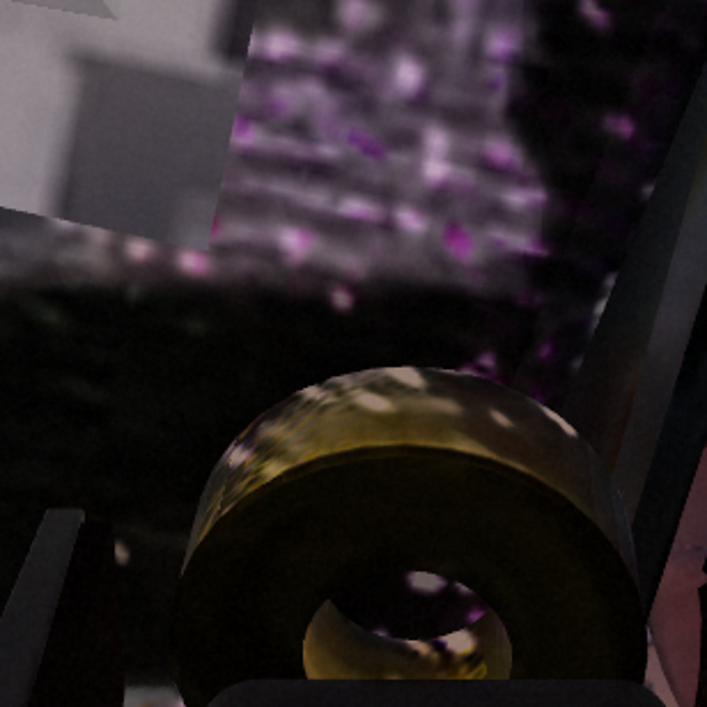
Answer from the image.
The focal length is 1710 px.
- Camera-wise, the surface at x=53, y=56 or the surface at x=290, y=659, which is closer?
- The surface at x=53, y=56
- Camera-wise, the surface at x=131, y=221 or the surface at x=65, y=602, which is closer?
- The surface at x=131, y=221
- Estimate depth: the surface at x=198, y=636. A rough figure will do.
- 17cm
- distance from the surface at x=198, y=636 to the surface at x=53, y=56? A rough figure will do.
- 8cm
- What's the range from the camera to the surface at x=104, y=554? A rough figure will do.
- 16cm
